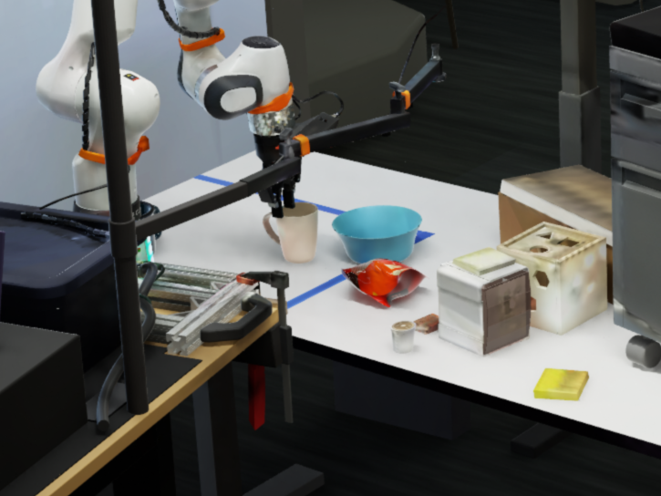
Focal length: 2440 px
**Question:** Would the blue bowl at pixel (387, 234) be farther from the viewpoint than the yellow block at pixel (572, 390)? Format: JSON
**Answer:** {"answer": true}

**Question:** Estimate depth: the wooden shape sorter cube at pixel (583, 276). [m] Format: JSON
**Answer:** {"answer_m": 4.35}

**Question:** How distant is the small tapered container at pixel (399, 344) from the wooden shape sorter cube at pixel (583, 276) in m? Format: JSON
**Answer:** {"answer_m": 0.35}

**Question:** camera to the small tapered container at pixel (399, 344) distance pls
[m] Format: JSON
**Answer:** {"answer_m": 4.29}

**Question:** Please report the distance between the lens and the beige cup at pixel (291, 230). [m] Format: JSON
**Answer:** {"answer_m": 4.67}

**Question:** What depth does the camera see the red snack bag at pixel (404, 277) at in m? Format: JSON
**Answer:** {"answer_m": 4.47}

